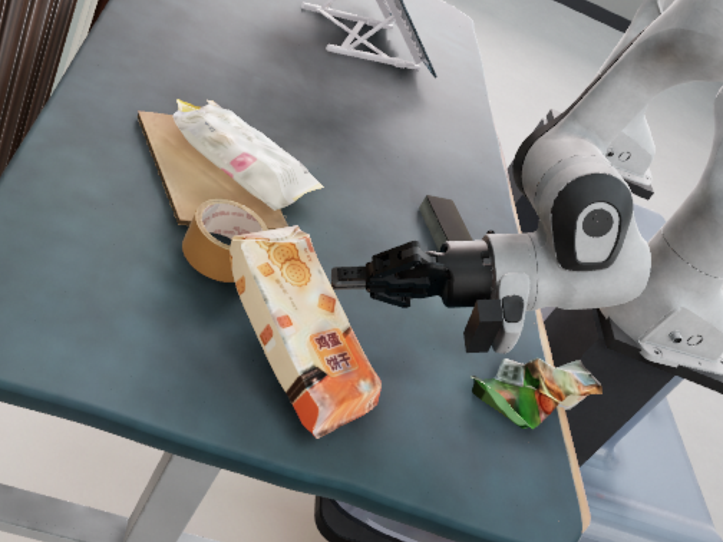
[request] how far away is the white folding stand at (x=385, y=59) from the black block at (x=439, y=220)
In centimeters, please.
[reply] 48.0 cm
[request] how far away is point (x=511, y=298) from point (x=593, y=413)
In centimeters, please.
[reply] 50.2 cm
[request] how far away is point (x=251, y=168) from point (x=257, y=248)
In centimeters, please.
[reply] 21.6 cm
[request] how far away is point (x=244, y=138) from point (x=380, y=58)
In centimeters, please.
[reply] 53.2 cm
